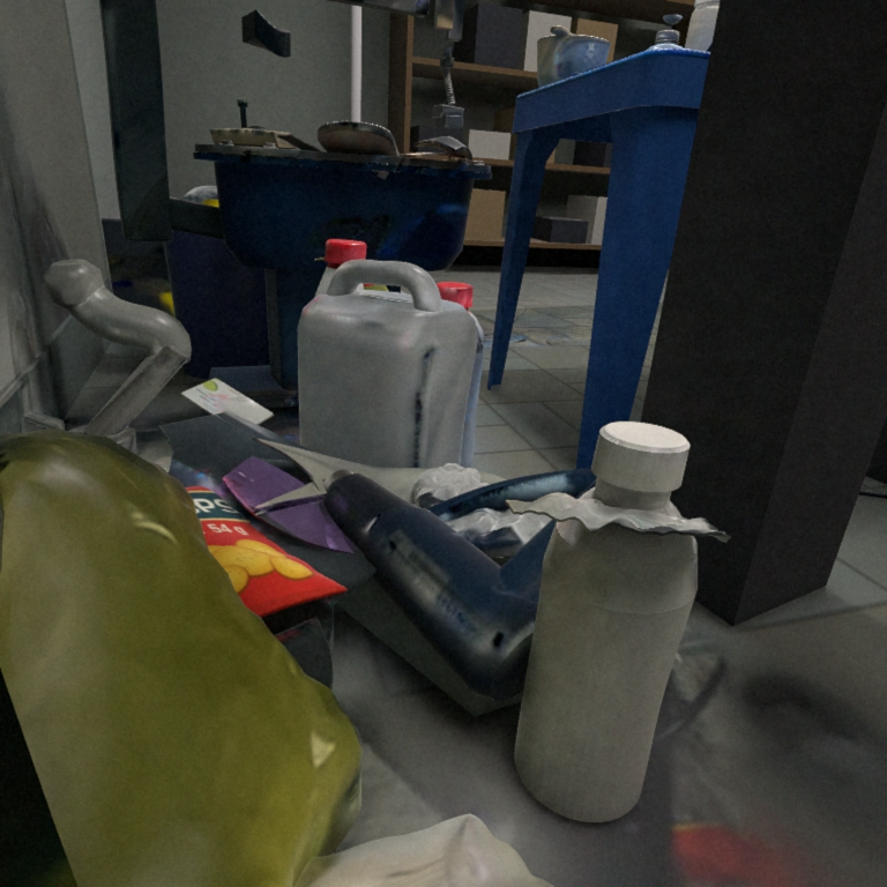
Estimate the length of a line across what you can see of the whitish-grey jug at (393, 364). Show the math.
Physical size ≈ 19.2 cm
Opposite edges: (298, 351), (471, 376)
Size in the image = √((471 − 298)² + (376 − 351)²) = 175 px
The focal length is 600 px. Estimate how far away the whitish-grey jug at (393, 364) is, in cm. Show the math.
Depth = focal length × physical size / size in the image = 600 × 19.2 / 175 = 65.8 cm
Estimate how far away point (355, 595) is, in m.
0.484
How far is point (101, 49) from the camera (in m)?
1.524
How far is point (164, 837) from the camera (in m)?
0.225
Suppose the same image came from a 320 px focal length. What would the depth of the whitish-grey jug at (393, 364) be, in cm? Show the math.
Depth = focal length × physical size / size in the image = 320 × 19.2 / 175 = 35.1 cm
